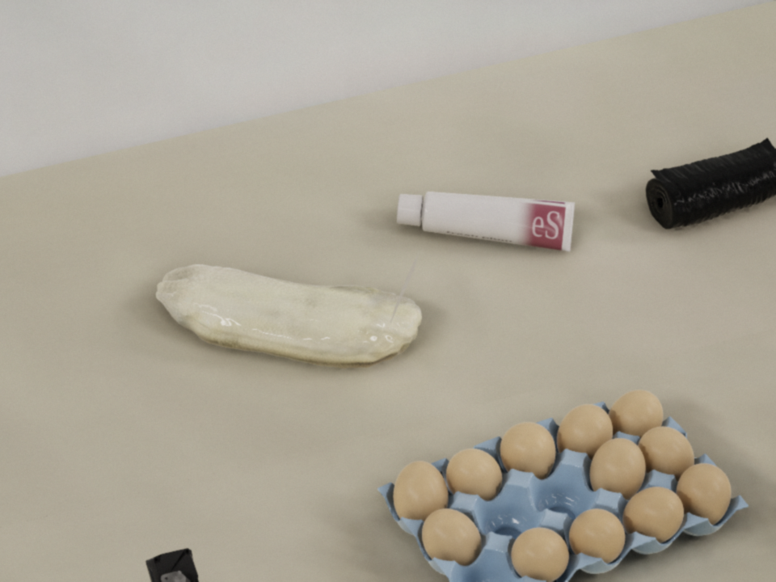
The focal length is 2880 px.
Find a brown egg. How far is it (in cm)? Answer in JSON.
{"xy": [588, 532], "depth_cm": 208.0}
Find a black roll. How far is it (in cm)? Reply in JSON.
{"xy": [689, 187], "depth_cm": 241.2}
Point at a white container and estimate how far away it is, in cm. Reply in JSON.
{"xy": [550, 228], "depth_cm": 239.6}
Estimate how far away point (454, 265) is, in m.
2.391
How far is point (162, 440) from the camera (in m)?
2.228
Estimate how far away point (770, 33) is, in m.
2.647
